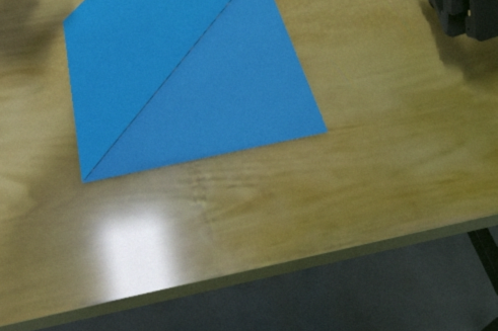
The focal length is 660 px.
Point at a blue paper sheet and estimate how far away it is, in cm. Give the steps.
Location: (136, 35)
Edge pixels: (72, 93), (293, 47)
Size in the image = √((293 − 72)² + (93 − 47)²) = 226 px
Physical size ≈ 20.7 cm
Depth = focal length × physical size / size in the image = 660 × 20.7 / 226 = 60.5 cm
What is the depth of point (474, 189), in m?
0.525
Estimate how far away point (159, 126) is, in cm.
57.2
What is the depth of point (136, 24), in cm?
63.8
